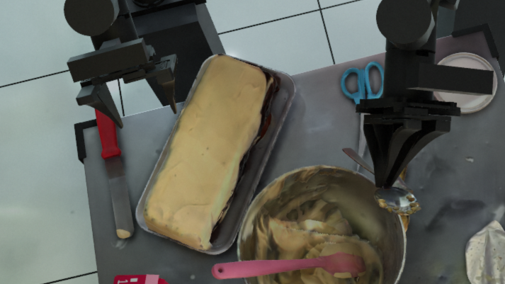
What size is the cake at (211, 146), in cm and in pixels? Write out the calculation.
Real size ≈ 29.7 cm
Edges: (169, 237), (250, 65)
Size in pixels = √((250 - 169)² + (237 - 65)²) = 190 px
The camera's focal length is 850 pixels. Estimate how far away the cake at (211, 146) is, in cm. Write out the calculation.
Distance from the camera = focal length × real size / size in pixels = 850 × 29.7 / 190 = 132.9 cm
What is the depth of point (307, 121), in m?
1.382
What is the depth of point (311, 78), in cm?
140.8
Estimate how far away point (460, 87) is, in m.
0.876
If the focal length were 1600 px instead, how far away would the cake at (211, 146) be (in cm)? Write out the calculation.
Distance from the camera = focal length × real size / size in pixels = 1600 × 29.7 / 190 = 250.1 cm
